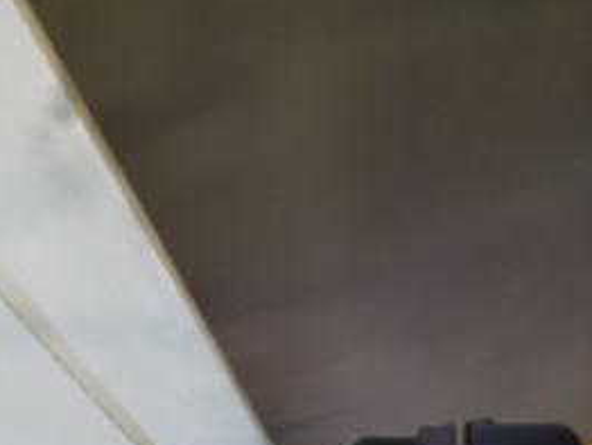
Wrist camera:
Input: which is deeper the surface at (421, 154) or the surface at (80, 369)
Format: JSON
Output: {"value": "surface at (80, 369)"}
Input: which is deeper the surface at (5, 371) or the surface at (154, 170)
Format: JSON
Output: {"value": "surface at (5, 371)"}
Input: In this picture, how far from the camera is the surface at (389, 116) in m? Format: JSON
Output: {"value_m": 0.611}
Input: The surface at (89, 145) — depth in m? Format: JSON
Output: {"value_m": 0.537}
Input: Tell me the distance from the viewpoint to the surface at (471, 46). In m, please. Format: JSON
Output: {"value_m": 0.574}
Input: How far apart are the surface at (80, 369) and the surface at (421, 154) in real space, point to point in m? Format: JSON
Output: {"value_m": 0.235}
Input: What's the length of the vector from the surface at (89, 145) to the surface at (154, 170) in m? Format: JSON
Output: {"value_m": 0.066}
